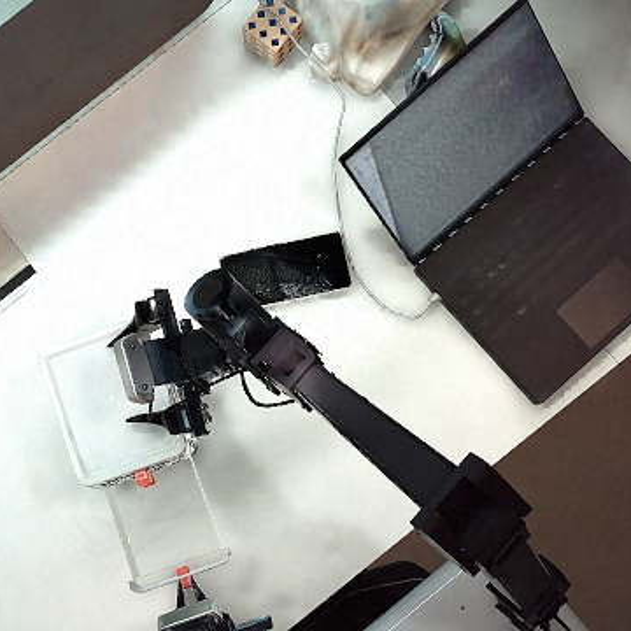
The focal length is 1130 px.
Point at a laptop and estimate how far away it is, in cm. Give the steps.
Location: (582, 263)
Opposite edges: (420, 85), (630, 323)
Size in pixels = √((630 − 420)² + (323 − 85)²) = 317 px
Actual size ≈ 40.8 cm
Depth = focal length × actual size ÷ size in pixels = 1130 × 40.8 ÷ 317 = 145.4 cm
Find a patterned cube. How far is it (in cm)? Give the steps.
Location: (276, 44)
Opposite edges: (248, 19), (285, 56)
Size in pixels = √((285 − 248)² + (56 − 19)²) = 52 px
Actual size ≈ 7.2 cm
Depth = focal length × actual size ÷ size in pixels = 1130 × 7.2 ÷ 52 = 156.5 cm
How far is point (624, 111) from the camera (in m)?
1.494
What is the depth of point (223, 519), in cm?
145.6
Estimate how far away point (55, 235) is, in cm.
152.3
